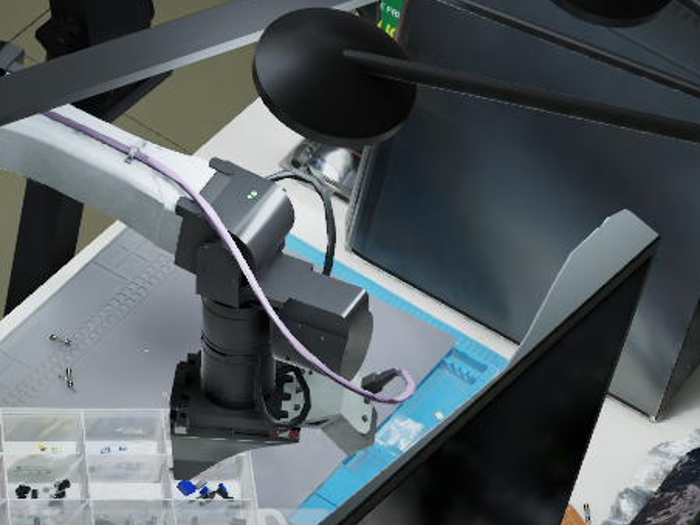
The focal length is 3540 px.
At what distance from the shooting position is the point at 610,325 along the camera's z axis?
2.662m

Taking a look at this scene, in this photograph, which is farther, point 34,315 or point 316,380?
point 34,315

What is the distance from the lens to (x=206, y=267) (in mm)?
2601

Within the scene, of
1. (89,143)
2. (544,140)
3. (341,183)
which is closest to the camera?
(89,143)

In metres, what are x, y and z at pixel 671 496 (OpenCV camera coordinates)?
(0.270, 0.196, 2.972)

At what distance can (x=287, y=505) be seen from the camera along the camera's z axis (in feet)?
9.732

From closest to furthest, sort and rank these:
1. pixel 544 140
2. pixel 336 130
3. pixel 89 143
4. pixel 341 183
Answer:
pixel 336 130
pixel 89 143
pixel 544 140
pixel 341 183

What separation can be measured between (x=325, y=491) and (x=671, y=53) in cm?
47.0

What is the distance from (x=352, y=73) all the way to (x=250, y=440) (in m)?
0.404

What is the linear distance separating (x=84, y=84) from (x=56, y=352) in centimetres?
64.6

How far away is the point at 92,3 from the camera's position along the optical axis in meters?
3.142

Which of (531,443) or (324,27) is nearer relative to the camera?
(324,27)

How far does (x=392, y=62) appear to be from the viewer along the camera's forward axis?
2425 mm

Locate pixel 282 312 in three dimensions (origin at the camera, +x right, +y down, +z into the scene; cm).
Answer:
(-5.0, 3.7, 262.5)

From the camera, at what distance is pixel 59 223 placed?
11.006 ft

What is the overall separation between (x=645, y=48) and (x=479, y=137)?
208 mm

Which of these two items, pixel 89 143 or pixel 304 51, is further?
pixel 89 143

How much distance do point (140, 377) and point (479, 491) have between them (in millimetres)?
519

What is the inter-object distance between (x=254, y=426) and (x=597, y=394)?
0.878ft

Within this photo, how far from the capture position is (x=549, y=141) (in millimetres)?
3008

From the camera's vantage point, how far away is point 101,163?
2610mm

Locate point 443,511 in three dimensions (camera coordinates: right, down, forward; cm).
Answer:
(6.8, 18.1, 256.7)

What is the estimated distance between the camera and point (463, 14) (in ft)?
9.771
